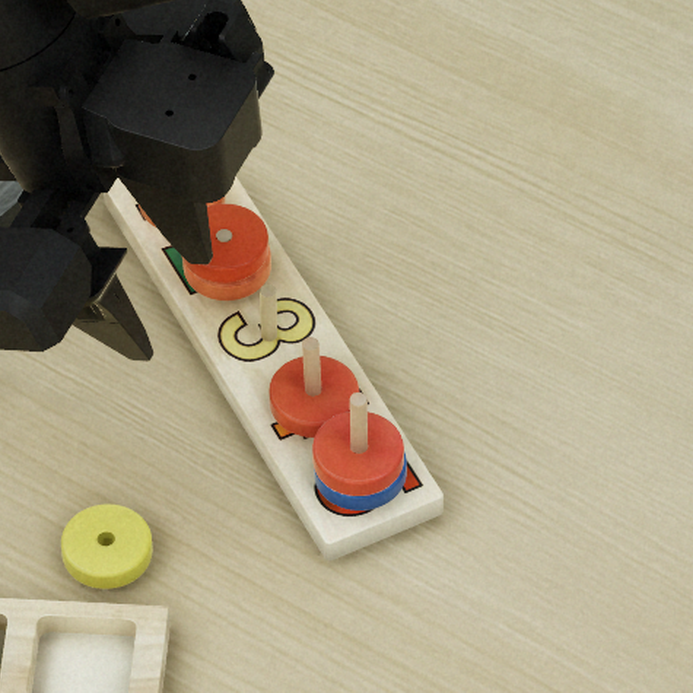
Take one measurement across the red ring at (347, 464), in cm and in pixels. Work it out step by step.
True size ≈ 3.7 cm
Edges: (312, 453), (404, 453)
Apparent size = 404 − 312 = 92 px
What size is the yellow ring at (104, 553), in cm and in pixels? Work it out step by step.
True size ≈ 3.6 cm
Edges: (61, 547), (151, 547)
Apparent size = 151 − 61 = 90 px
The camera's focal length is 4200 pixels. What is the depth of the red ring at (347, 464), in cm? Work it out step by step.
Depth = focal length × true size / apparent size = 4200 × 3.7 / 92 = 168.9 cm
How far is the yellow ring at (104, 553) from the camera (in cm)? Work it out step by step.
Depth = focal length × true size / apparent size = 4200 × 3.6 / 90 = 168.0 cm
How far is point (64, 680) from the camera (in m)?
1.647
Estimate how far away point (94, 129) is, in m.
1.595
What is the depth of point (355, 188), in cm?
180.9
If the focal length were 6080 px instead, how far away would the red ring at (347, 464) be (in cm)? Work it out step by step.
Depth = focal length × true size / apparent size = 6080 × 3.7 / 92 = 244.5 cm
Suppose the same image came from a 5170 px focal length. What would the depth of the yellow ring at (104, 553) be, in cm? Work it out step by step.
Depth = focal length × true size / apparent size = 5170 × 3.6 / 90 = 206.8 cm
